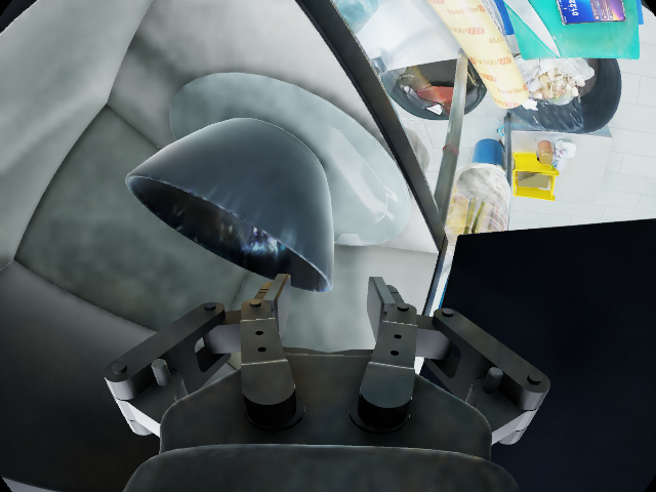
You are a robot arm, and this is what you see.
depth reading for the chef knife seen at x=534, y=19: 324 mm
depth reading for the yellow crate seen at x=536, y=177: 1331 mm
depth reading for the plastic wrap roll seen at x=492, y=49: 401 mm
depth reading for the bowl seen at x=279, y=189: 136 mm
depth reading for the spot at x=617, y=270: 121 mm
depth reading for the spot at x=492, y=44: 392 mm
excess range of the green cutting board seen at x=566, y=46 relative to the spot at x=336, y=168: 134 mm
